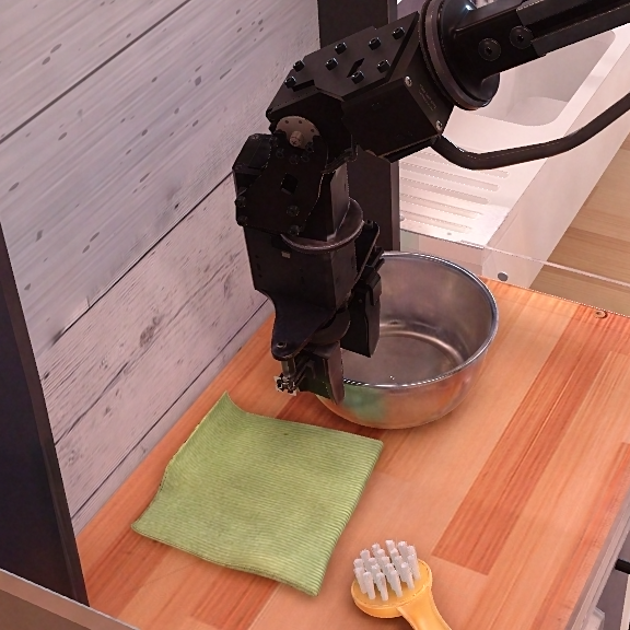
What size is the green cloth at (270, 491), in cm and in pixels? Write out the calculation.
Real size: about 10.0 cm
Edge pixels: (174, 453), (347, 522)
Size in the image = sqrt((347 - 174)^2 + (522 - 453)^2) = 186 px
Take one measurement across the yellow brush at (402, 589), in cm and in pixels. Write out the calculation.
Real size: about 3.7 cm
Edge pixels: (357, 606), (431, 579)
Size in the image = sqrt((431 - 357)^2 + (606 - 579)^2) = 79 px
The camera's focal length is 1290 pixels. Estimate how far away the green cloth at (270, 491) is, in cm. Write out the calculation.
Distance from the camera = focal length * real size / size in the image = 1290 * 10.0 / 186 = 69.4 cm
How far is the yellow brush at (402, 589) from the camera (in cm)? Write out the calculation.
Distance from the camera = focal length * real size / size in the image = 1290 * 3.7 / 79 = 60.4 cm
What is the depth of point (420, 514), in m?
0.659
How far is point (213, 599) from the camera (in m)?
0.622
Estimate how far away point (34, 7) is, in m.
0.517
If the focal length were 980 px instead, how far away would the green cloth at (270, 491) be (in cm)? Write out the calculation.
Distance from the camera = focal length * real size / size in the image = 980 * 10.0 / 186 = 52.7 cm
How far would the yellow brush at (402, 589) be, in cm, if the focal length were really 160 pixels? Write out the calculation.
Distance from the camera = focal length * real size / size in the image = 160 * 3.7 / 79 = 7.5 cm
